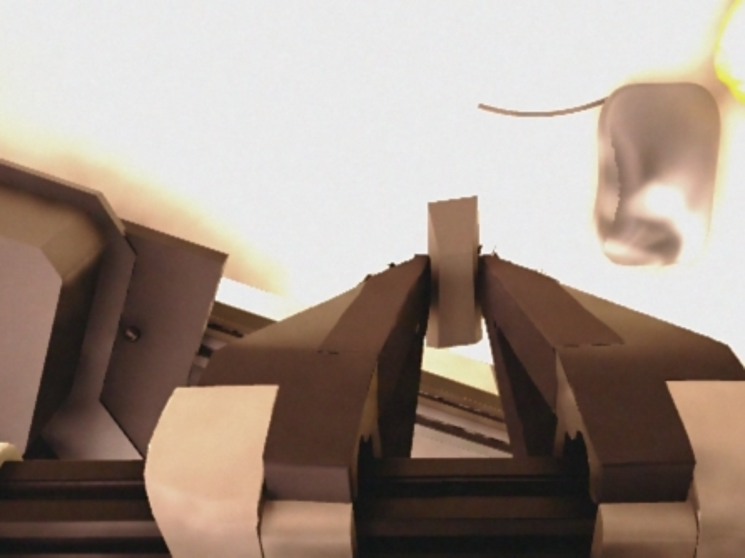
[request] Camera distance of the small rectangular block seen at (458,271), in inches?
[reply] I'd say 5.9 in.
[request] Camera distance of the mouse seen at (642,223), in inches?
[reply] I'd say 12.5 in.
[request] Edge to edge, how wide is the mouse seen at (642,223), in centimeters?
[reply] The mouse seen at (642,223): about 5.7 cm.
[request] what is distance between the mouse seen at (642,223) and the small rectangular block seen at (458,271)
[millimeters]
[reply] Just about 197 mm.
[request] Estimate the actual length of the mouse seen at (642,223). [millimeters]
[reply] About 93 mm, I think.
